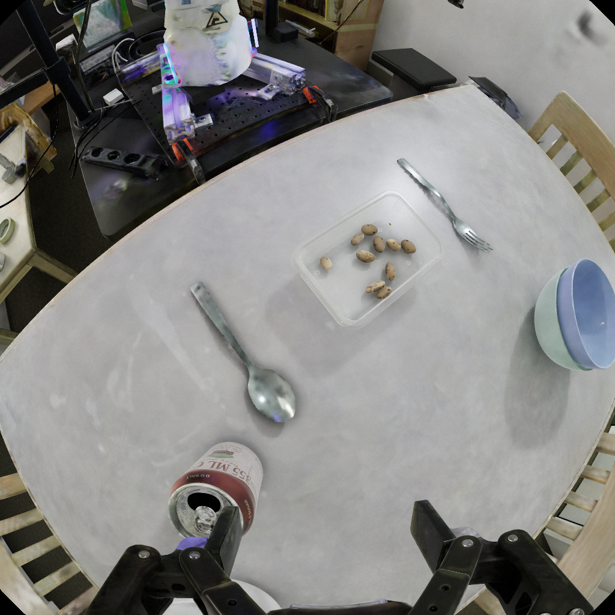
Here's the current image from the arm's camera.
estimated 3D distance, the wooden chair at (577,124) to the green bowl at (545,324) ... 601 mm
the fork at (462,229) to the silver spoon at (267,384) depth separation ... 67 mm
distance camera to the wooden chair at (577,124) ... 376 mm
